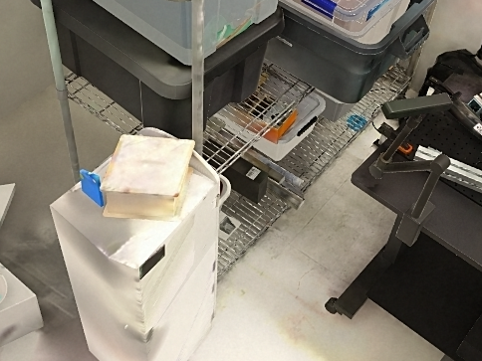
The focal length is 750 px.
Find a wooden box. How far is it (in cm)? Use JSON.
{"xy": [158, 171], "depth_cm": 168.8}
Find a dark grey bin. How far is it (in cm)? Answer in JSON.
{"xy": [334, 53], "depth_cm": 204.8}
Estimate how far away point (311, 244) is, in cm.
267.8
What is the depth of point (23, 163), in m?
2.73
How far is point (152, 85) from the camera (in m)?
1.78
